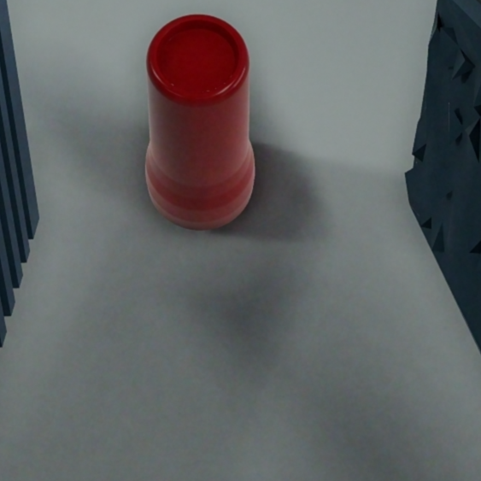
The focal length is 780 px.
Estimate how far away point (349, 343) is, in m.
0.098
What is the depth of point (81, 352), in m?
0.097
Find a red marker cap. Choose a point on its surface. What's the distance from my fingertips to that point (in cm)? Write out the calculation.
Where the fingertips would meet: at (217, 107), depth ~ 7.5 cm
Red marker cap: at (182, 76), depth ~ 7.5 cm
Ahead = object depth - fingertip depth = 7.5 - 7.5 = 0.0 cm
Right of the fingertips ~ -0.3 cm
Down from the fingertips ~ -0.3 cm
Straight-line distance = sqrt(ahead**2 + right**2 + down**2) = sqrt(0.0**2 + (-0.3)**2 + (-0.3)**2) = 0.4 cm
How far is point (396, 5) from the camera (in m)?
0.114
